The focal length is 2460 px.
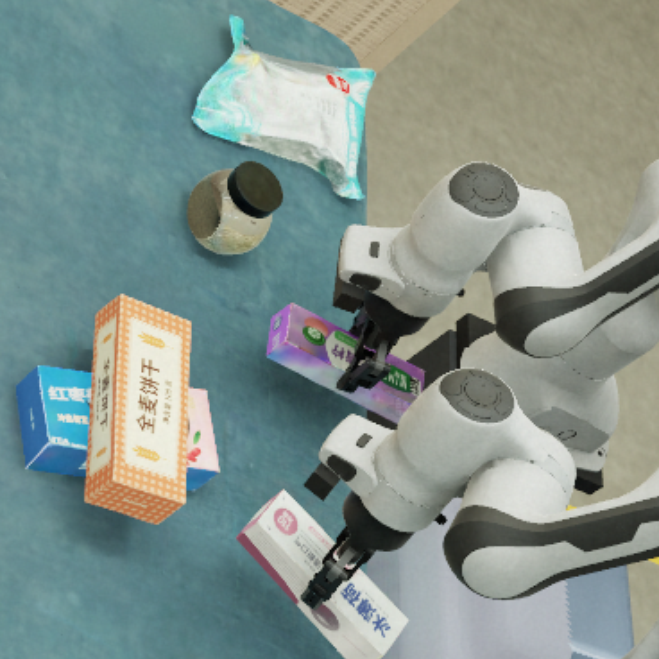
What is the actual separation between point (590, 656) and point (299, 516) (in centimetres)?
46.9

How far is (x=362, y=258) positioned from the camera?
2565mm

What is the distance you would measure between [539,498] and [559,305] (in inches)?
10.04

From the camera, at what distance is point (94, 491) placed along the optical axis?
2.441 m

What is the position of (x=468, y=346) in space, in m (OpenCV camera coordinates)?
(0.165, 0.020, 2.954)

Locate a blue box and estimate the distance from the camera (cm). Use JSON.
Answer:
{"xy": [47, 430], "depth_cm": 246.6}

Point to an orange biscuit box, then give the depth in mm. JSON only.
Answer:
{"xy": [160, 346], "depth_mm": 2541}

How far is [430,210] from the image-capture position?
249.6cm

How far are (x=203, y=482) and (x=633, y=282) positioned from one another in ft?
1.635

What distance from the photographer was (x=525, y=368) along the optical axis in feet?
9.399

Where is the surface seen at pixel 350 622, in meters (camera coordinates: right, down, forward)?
(0.021, 0.298, 2.511)

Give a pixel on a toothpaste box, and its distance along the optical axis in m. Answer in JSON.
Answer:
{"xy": [348, 625], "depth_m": 2.515}

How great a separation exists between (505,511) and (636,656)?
312 mm

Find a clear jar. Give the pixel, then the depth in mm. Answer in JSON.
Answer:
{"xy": [217, 215], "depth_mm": 2748}

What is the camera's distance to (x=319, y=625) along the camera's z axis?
253.3 centimetres

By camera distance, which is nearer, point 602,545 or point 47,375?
point 602,545

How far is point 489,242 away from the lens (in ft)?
8.186

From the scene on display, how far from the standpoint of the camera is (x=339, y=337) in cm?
271.9

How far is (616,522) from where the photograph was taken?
7.312ft
